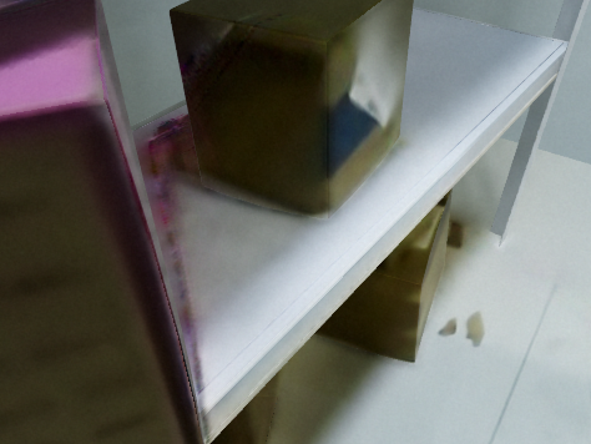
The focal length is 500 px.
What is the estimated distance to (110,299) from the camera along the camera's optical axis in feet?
0.702

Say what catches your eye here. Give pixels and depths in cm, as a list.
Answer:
- brown cardboard box [312,105]: 42.0 cm

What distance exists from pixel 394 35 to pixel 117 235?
39.6cm

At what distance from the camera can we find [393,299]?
0.796m

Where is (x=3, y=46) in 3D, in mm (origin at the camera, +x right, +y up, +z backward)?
(-106, 64, -188)

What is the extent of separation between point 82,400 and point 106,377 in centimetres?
1.9

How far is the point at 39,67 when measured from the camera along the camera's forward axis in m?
0.173

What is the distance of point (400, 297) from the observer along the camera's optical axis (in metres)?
0.785

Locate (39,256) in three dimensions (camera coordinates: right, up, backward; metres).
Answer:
(-0.095, -0.013, -0.187)

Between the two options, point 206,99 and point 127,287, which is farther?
point 206,99

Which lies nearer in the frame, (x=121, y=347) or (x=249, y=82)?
(x=121, y=347)

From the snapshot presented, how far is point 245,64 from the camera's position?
0.429 m

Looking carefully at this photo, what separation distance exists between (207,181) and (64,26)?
1.134 ft

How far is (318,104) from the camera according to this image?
0.416 m

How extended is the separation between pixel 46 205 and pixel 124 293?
0.056 m

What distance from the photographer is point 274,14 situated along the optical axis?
1.384ft

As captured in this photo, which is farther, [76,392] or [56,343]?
[76,392]

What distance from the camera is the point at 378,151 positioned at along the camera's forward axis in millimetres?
561
